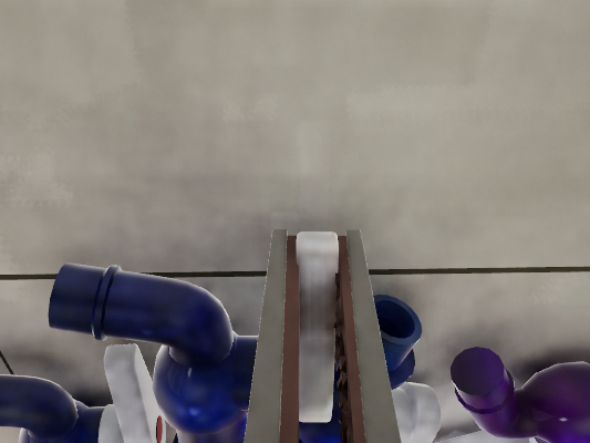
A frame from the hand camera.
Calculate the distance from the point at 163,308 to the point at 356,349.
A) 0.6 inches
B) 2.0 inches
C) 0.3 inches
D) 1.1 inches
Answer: B) 2.0 inches
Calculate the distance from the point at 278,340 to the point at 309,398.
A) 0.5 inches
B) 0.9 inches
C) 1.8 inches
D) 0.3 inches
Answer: C) 1.8 inches
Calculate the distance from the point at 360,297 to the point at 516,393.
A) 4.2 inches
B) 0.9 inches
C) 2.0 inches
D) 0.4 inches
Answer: A) 4.2 inches
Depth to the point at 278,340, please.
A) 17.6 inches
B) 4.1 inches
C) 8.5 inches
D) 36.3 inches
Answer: B) 4.1 inches
